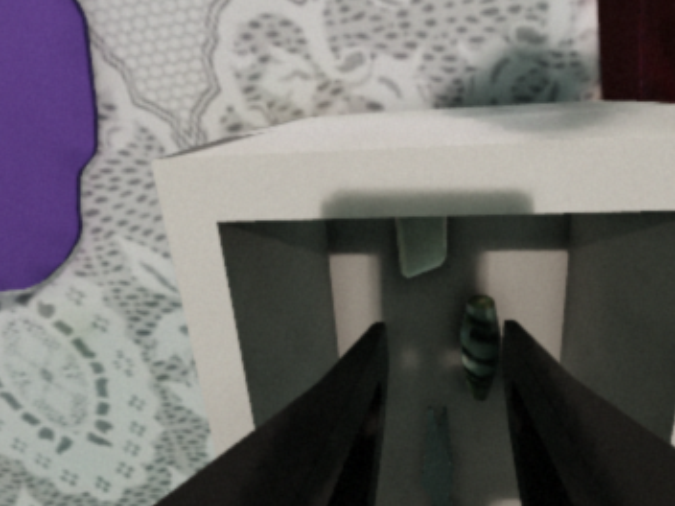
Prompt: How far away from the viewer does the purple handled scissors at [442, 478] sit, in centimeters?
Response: 22.7

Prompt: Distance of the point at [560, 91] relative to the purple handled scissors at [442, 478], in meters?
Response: 0.197

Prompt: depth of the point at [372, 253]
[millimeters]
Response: 190

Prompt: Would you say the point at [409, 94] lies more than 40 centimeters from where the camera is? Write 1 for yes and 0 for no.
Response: 0

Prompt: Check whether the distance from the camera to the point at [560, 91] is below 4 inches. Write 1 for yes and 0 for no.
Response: 0

